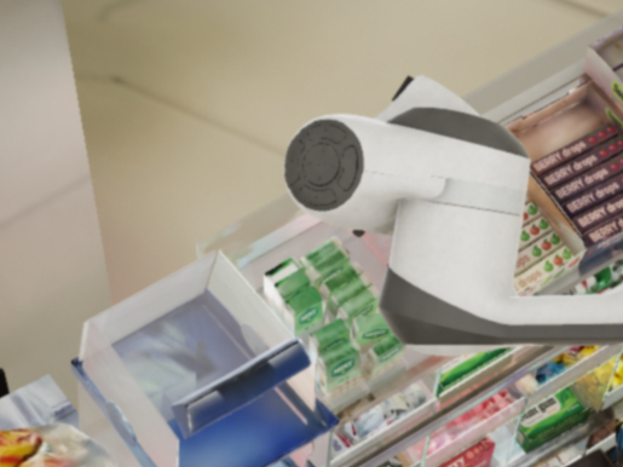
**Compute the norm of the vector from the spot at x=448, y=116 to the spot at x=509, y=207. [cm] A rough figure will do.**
8

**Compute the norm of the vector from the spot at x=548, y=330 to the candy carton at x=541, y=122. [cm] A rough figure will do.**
49

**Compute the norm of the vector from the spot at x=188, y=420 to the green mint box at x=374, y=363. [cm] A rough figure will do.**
20

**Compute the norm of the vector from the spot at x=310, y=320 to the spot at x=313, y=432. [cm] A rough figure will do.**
10

